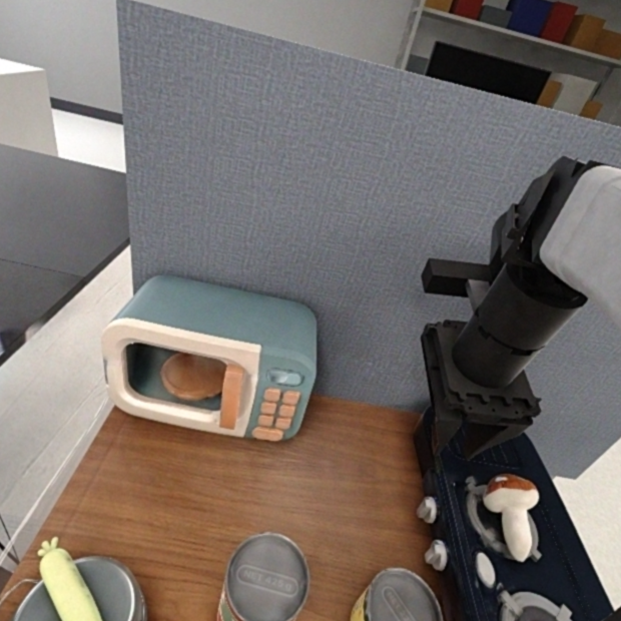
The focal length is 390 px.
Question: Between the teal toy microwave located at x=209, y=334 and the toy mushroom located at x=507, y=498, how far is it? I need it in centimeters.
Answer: 35.9 cm

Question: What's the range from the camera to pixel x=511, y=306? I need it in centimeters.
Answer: 27.5 cm

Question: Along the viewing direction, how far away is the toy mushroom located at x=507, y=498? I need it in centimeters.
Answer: 41.0 cm

